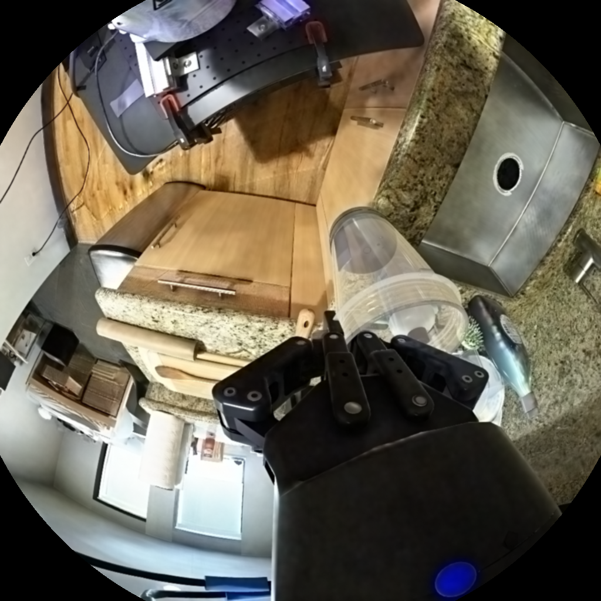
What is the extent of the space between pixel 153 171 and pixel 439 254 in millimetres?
1341

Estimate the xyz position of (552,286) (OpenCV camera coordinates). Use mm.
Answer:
(706, -40, 374)

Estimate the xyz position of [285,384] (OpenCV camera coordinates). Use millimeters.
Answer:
(-8, 45, 119)

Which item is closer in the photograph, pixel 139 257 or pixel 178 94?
pixel 178 94

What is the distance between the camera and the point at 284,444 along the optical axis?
0.06 m

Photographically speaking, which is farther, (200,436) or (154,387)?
(200,436)

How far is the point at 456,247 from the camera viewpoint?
499 mm

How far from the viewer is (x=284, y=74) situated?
23.5 cm

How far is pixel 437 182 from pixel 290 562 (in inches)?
14.42

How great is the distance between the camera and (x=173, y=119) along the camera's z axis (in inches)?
9.59

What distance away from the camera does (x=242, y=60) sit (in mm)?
206

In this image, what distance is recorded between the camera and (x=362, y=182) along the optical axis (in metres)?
0.45

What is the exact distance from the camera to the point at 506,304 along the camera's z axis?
0.43 meters

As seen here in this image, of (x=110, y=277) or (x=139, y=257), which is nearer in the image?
(x=139, y=257)

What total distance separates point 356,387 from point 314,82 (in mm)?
1140

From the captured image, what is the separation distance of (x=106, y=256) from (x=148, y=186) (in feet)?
2.23

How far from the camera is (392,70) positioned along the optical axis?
0.950 feet
